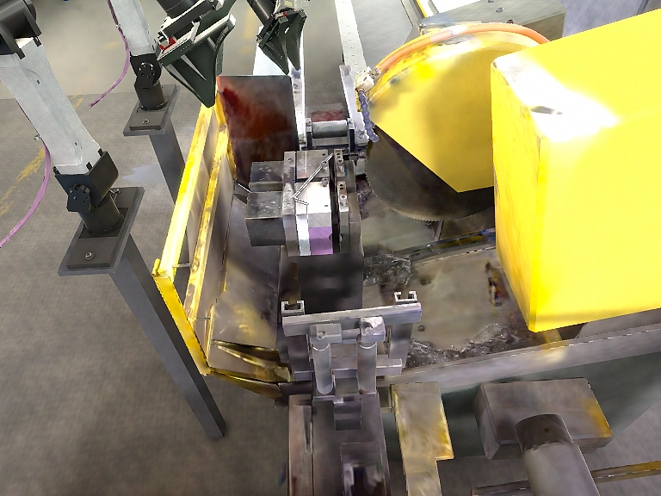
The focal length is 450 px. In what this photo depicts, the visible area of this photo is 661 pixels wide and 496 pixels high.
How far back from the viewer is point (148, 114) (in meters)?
1.114

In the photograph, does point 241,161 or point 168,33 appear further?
point 241,161

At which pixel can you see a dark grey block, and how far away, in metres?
(271,228), 1.040 metres

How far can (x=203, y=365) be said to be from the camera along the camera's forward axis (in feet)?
3.343

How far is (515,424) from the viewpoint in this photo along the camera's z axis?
1031 mm

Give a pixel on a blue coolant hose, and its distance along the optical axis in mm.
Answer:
(374,139), 937 mm

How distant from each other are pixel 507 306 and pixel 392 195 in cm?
41.5

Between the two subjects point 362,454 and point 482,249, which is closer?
point 362,454

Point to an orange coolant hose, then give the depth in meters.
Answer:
(392, 58), 0.873 meters

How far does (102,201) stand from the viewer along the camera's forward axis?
0.800 metres

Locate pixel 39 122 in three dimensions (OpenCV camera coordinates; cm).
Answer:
(-43.3, -18.6, 66.7)

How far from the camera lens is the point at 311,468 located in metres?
0.967

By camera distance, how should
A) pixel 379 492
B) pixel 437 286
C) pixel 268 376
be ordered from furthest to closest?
pixel 437 286
pixel 268 376
pixel 379 492

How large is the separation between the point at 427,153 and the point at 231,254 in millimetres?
654

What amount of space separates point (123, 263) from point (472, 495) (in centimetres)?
92.0

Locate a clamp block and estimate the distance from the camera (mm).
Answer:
[314,213], 997 mm

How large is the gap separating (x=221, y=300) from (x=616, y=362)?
39.22 inches

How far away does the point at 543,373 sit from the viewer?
3.580 ft

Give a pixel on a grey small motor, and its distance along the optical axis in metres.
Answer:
(571, 421), 1.033 metres

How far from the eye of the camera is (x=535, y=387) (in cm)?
109.2

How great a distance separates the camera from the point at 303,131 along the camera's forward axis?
154.9 cm

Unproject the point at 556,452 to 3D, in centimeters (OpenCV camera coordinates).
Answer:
(45.8, 41.4, 90.9)
